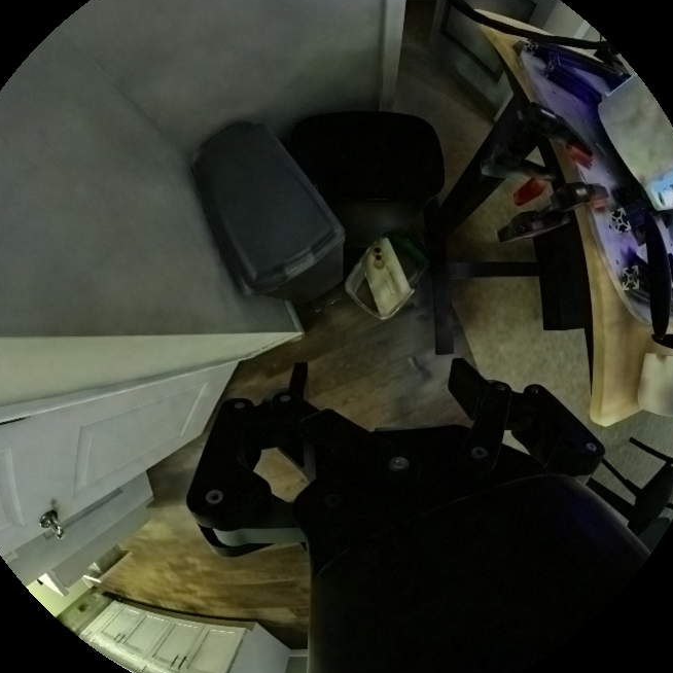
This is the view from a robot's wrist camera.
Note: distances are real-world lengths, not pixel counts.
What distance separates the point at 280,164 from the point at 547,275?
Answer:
About 1069mm.
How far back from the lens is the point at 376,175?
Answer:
About 939mm.
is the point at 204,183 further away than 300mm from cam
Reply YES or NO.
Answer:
YES.
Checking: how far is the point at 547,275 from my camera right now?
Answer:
About 880mm.
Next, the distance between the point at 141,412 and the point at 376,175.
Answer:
About 1132mm.
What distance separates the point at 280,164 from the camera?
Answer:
About 508mm.
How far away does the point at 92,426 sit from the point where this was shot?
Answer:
About 409mm.
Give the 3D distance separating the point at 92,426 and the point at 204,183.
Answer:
About 613mm.
